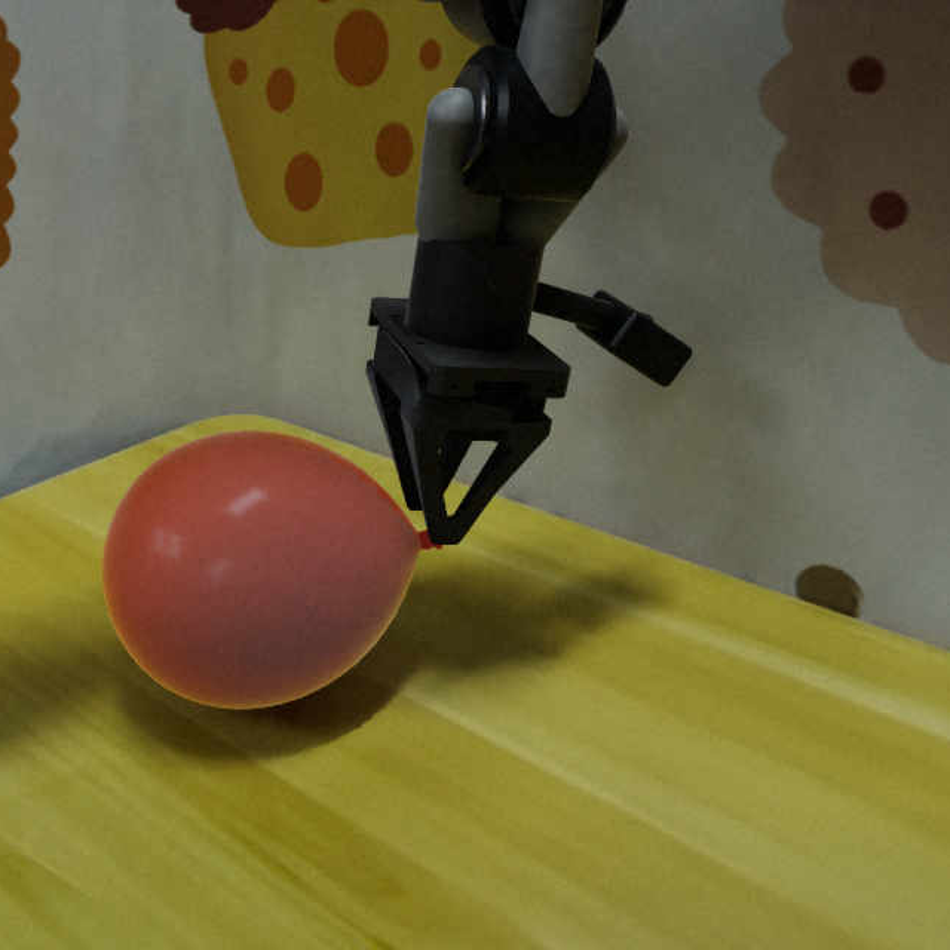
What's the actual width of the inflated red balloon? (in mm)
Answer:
134
